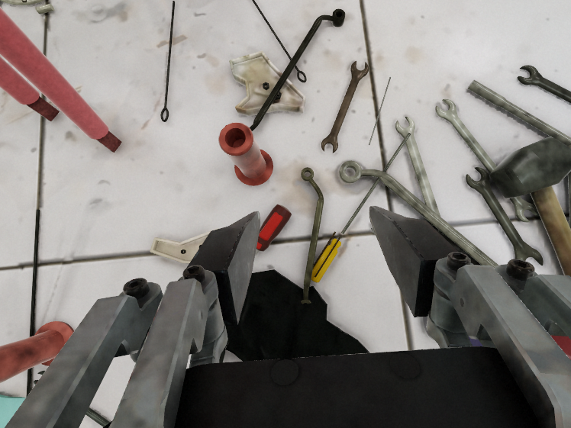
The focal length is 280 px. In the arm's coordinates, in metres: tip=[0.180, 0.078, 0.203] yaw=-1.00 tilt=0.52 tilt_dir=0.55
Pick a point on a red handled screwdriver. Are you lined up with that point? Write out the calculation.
Red handled screwdriver: pixel (275, 220)
Going straight down, the gripper lands at: (309, 230)
Error right in the picture ≈ -0.033 m
Error up in the picture ≈ 0.011 m
Picture right, in the arm's axes = (cos(yaw), sin(yaw)) = (cos(-1.00), sin(-1.00)) = (0.540, -0.841)
Picture up, in the arm's axes = (-sin(yaw), cos(yaw)) = (0.841, 0.540)
Move = error right × picture right + error up × picture up = -0.033 × (0.540, -0.841) + 0.011 × (0.841, 0.540) = (-0.009, 0.034) m
Goal = tip + move = (0.180, 0.078) + (-0.009, 0.034) = (0.171, 0.112) m
Length of the move = √((-0.009)² + 0.034²) = 0.035 m
Lined up (within 0.02 m)? 0.035 ≥ 0.02, so no
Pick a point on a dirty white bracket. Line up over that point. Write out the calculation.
Dirty white bracket: pixel (261, 79)
Going straight down, the gripper lands at: (309, 230)
Error right in the picture ≈ -0.045 m
Error up in the picture ≈ 0.174 m
Picture right, in the arm's axes = (cos(yaw), sin(yaw)) = (cos(-1.00), sin(-1.00)) = (0.540, -0.841)
Picture up, in the arm's axes = (-sin(yaw), cos(yaw)) = (0.841, 0.540)
Move = error right × picture right + error up × picture up = -0.045 × (0.540, -0.841) + 0.174 × (0.841, 0.540) = (0.122, 0.132) m
Goal = tip + move = (0.180, 0.078) + (0.122, 0.132) = (0.302, 0.210) m
Length of the move = √(0.122² + 0.132²) = 0.180 m
Lined up already (within 0.02 m)? 0.180 ≥ 0.02, so no
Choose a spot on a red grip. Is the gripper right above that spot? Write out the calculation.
Red grip: pixel (246, 155)
Going straight down, the gripper lands at: (309, 230)
Error right in the picture ≈ -0.050 m
Error up in the picture ≈ 0.062 m
Picture right, in the arm's axes = (cos(yaw), sin(yaw)) = (cos(-1.00), sin(-1.00)) = (0.540, -0.841)
Picture up, in the arm's axes = (-sin(yaw), cos(yaw)) = (0.841, 0.540)
Move = error right × picture right + error up × picture up = -0.050 × (0.540, -0.841) + 0.062 × (0.841, 0.540) = (0.025, 0.076) m
Goal = tip + move = (0.180, 0.078) + (0.025, 0.076) = (0.205, 0.154) m
Length of the move = √(0.025² + 0.076²) = 0.080 m
Lined up (within 0.02 m)? 0.080 ≥ 0.02, so no
